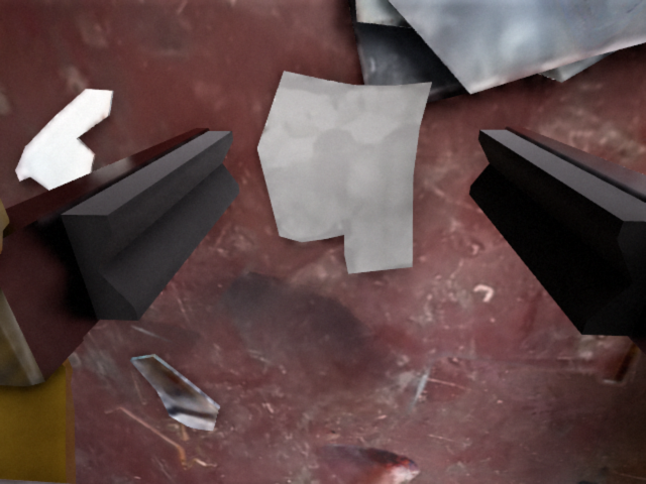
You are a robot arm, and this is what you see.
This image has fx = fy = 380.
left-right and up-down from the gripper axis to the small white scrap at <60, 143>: left: 4 in / up: 0 in
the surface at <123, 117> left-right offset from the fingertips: left: 3 in
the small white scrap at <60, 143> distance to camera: 6 in
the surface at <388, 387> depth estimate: 8 in
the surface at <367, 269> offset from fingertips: right: 0 in / down: 2 in / forward: 0 in
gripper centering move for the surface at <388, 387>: right: 1 in / down: 5 in
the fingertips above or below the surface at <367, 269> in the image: above
